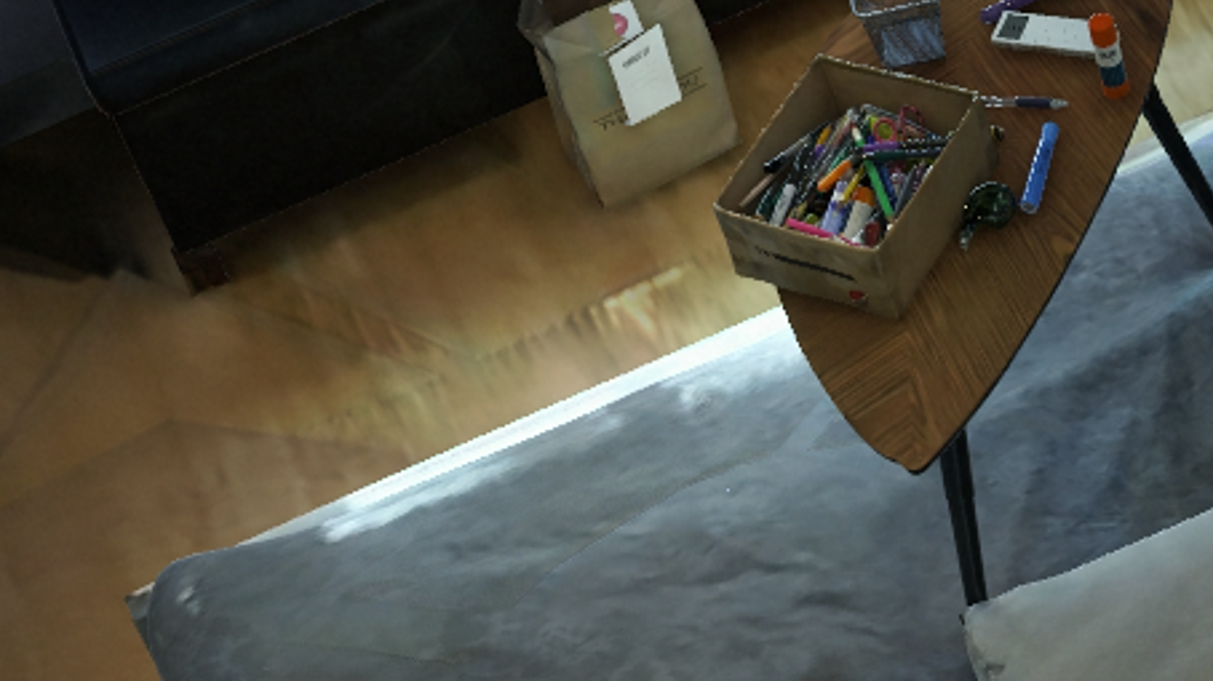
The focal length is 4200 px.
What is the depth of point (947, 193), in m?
4.363
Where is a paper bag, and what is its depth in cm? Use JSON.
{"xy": [631, 60], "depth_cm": 566.2}
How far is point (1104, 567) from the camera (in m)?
4.448
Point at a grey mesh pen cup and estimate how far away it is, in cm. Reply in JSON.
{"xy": [901, 33], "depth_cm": 460.5}
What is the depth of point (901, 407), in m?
4.256
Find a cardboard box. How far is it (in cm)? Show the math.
Position in the image: (810, 260)
Endpoints: (789, 288), (923, 80)
Size in the image = √((923 − 789)² + (288 − 80)²) = 247 px
Actual size ≈ 26.3 cm
Distance = focal length × actual size / size in the image = 4200 × 26.3 / 247 = 447.2 cm
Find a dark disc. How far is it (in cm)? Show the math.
Position in the image: (981, 212)
Endpoints: (961, 222), (1015, 195)
Size in the image = √((1015 − 961)² + (222 − 195)²) = 60 px
Actual size ≈ 6.2 cm
Distance = focal length × actual size / size in the image = 4200 × 6.2 / 60 = 434.0 cm
